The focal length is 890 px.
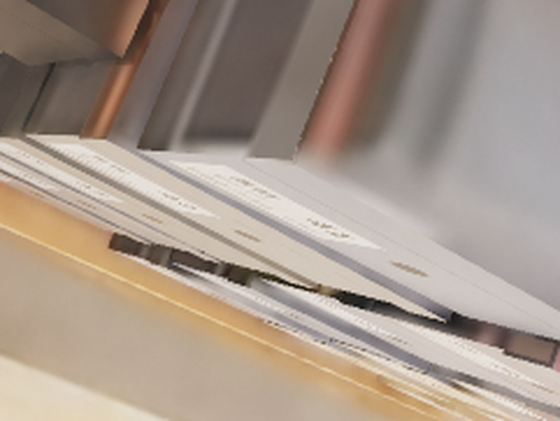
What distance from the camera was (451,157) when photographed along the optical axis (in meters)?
0.300

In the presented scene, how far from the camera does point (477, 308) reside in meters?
0.425

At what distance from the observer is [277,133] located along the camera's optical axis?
27.9 cm

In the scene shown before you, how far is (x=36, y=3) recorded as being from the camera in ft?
1.085

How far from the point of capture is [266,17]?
0.315 meters

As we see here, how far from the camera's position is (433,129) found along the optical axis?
0.966ft

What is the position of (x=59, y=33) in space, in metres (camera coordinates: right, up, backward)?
(-0.090, 0.072, -0.355)

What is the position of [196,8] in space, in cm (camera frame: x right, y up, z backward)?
(-3.5, 8.4, -36.6)

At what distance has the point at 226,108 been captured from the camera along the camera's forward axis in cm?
31.1

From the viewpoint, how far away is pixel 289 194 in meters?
0.323

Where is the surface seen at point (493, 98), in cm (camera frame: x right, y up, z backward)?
(7.2, 3.8, -30.9)

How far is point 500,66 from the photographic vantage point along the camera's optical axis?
1.015 feet
